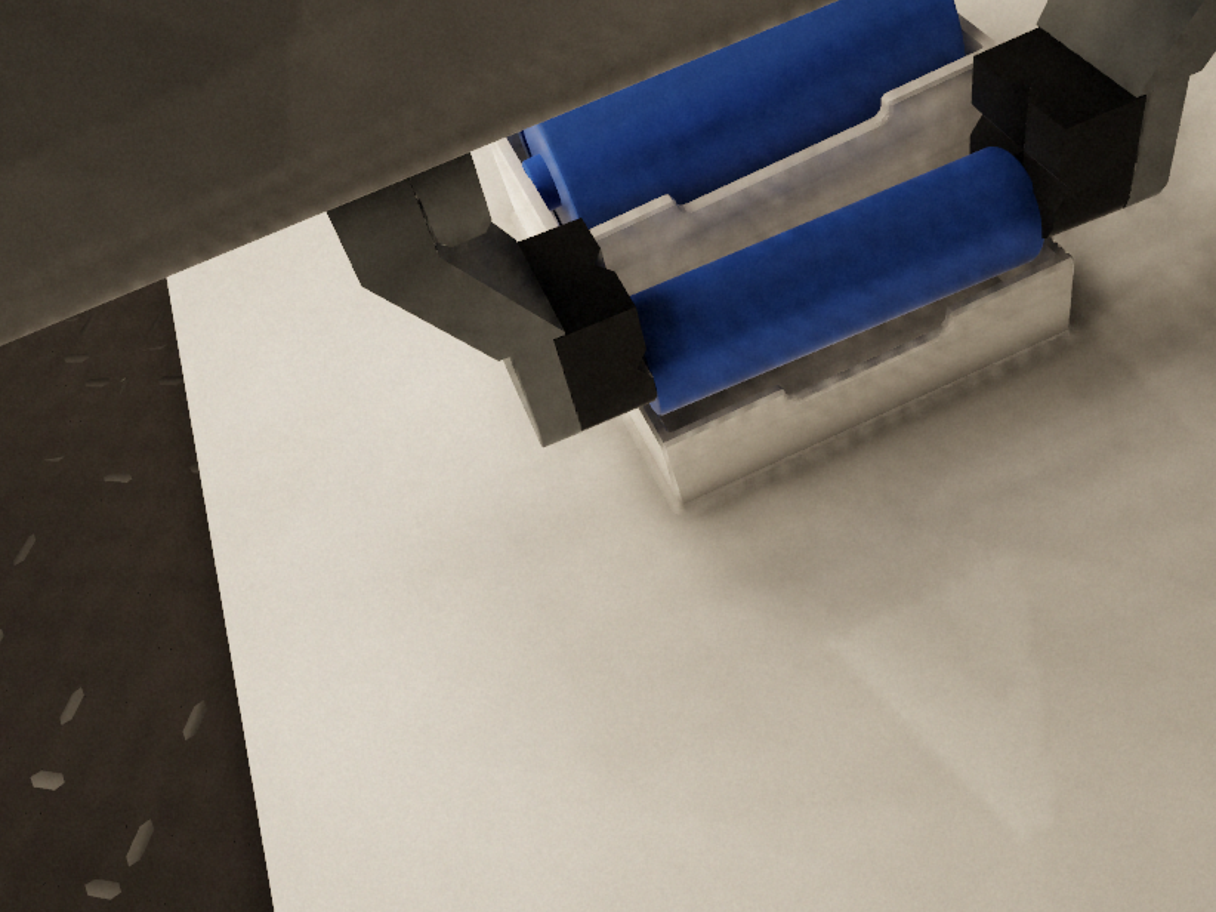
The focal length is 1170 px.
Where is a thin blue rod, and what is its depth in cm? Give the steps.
Pixel: (743, 299)
Opposite edges: (811, 220), (857, 333)
Size in pixels = √((857 - 811)² + (333 - 220)²) = 122 px
Actual size ≈ 1.5 cm
Depth = focal length · actual size / size in pixels = 1170 · 1.5 / 122 = 14.4 cm
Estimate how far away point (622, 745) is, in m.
0.133
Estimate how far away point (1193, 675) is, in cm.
11.9
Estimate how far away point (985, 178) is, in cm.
13.6
